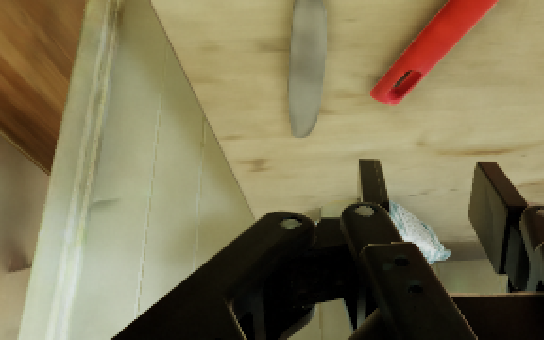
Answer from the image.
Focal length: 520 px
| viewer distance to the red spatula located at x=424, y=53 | 271 millimeters |
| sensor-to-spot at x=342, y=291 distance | 124 millimeters |
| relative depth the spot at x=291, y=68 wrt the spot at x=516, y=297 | 205 millimeters |
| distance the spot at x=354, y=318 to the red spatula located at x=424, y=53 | 189 millimeters |
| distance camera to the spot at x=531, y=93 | 310 millimeters |
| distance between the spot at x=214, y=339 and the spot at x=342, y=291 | 47 millimeters |
